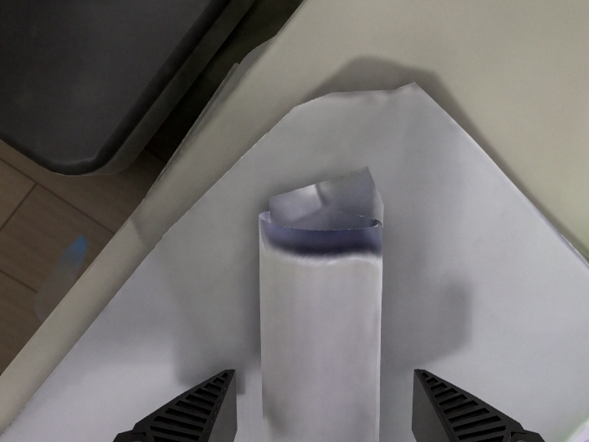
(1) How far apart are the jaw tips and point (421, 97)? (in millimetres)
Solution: 132 millimetres
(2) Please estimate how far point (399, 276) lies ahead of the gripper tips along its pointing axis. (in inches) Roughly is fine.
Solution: 1 inch
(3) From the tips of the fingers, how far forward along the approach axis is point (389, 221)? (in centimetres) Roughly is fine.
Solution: 2 centimetres
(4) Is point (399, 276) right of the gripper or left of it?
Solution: Right
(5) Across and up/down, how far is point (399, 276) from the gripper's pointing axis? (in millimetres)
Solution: Right by 36 millimetres; up by 44 millimetres
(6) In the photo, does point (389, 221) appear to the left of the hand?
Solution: No
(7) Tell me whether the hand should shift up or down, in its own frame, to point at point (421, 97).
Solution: Up
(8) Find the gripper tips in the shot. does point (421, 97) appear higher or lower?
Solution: Higher
